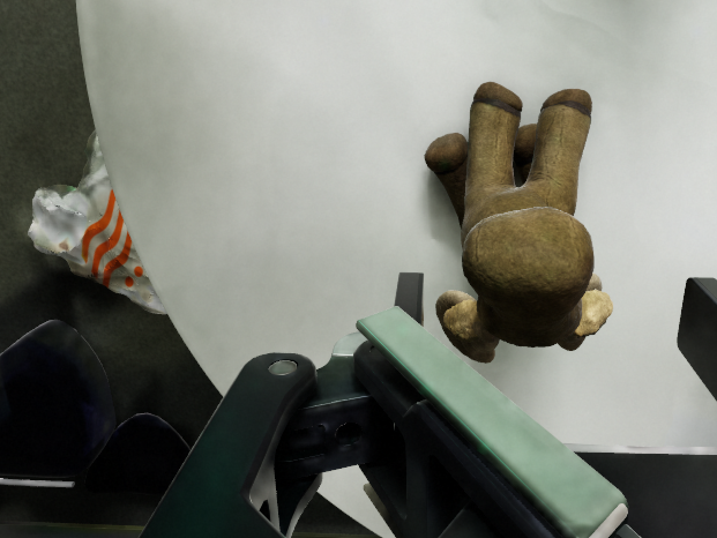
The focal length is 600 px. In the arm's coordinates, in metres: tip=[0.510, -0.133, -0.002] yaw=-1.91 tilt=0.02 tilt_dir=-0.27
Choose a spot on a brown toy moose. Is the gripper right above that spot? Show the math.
Brown toy moose: pixel (554, 286)
Where the gripper would land: (523, 239)
Error right in the picture: about 0.011 m
Error up in the picture: about -0.015 m
Picture right, in the arm's axes = (cos(yaw), sin(yaw)) = (cos(-1.91), sin(-1.91)) = (-0.333, -0.943)
Picture up, in the arm's axes = (-sin(yaw), cos(yaw)) = (0.943, -0.333)
Move = error right * picture right + error up * picture up = 0.011 * (-0.333, -0.943) + (-0.015) * (0.943, -0.333) = (-0.018, -0.005) m
New position = tip + move = (0.510, -0.133) + (-0.018, -0.005) = (0.492, -0.138) m
Length of the move = sqrt((-0.018)^2 + (-0.005)^2) = 0.019 m
Lined up (within 0.02 m)? 0.019 < 0.02, so yes
